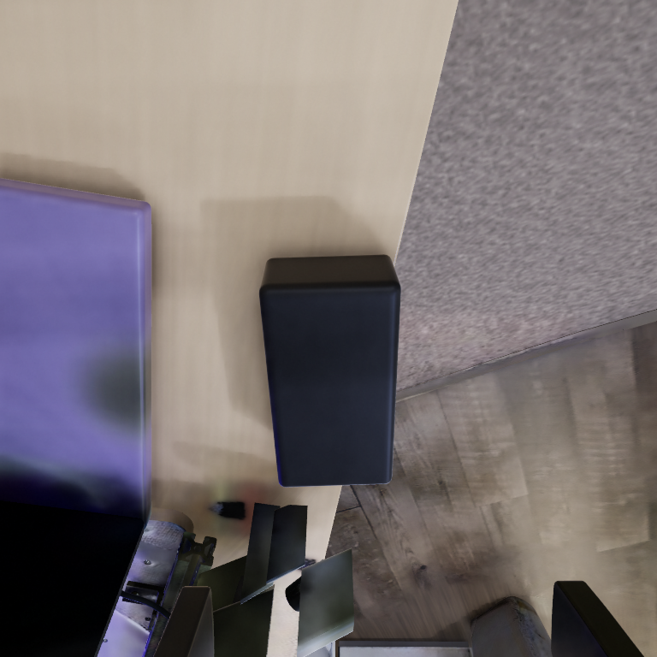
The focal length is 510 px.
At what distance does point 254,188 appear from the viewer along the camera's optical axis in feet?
0.932

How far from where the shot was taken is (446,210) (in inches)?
40.97

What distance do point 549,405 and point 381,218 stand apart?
45.35 inches

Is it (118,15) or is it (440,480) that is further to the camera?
(440,480)

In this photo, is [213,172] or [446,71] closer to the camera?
[213,172]

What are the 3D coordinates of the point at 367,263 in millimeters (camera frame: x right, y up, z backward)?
(22, 36, -286)

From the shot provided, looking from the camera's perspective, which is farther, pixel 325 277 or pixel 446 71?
pixel 446 71

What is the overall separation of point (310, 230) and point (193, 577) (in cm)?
29.1

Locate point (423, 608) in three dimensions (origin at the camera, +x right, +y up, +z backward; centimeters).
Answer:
(31.6, -93.0, -168.7)

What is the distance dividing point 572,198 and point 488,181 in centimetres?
17.9

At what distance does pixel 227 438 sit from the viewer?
372 mm

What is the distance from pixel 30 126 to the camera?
10.52 inches

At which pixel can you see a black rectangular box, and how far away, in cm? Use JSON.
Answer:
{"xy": [339, 393], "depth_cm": 29.4}

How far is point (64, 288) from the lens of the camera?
28.7 centimetres

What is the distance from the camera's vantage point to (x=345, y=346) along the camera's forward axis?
10.98 inches

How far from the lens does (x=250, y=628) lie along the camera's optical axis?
1.133 ft

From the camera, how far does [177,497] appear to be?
0.402 m

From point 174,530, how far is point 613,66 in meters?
1.031
